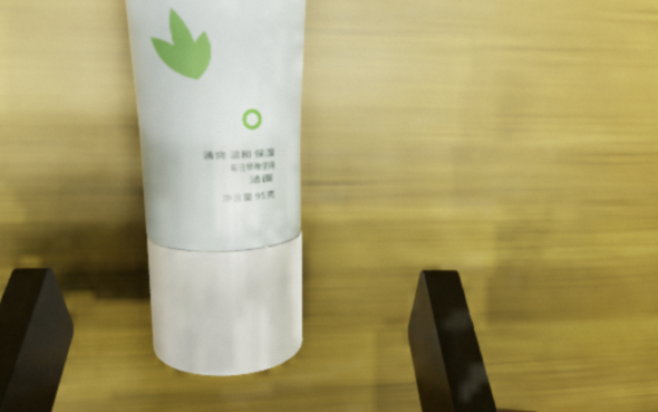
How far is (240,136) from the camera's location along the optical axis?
14.1 cm

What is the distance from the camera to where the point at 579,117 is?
0.688 feet

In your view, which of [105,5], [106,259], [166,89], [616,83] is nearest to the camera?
[166,89]

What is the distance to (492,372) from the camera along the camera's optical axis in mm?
235

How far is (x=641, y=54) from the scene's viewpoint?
20.8 cm

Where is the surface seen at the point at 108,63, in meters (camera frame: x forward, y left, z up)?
(0.168, 0.062, 0.040)

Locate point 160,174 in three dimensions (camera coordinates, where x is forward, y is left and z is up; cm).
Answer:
(14.5, 4.1, 0.7)

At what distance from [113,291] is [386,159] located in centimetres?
9.6

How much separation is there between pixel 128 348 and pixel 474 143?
5.11 inches

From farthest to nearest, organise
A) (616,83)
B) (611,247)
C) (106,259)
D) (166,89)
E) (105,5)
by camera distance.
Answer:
(611,247), (616,83), (106,259), (105,5), (166,89)

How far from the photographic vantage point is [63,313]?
0.123 metres

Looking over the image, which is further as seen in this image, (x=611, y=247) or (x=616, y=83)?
(x=611, y=247)

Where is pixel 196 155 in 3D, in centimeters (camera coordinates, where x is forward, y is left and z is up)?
(14.0, 3.1, 1.2)

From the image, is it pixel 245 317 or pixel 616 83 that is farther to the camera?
pixel 616 83

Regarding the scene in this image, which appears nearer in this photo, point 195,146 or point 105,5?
point 195,146

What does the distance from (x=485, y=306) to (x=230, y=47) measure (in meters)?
0.136

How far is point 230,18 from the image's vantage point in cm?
13.7

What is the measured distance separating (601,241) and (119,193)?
0.545 ft

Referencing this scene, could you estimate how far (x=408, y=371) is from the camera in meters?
0.226

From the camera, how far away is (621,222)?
0.227 m

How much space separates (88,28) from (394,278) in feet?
0.405

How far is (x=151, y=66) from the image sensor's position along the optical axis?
5.54 inches

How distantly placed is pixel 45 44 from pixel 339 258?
0.109m
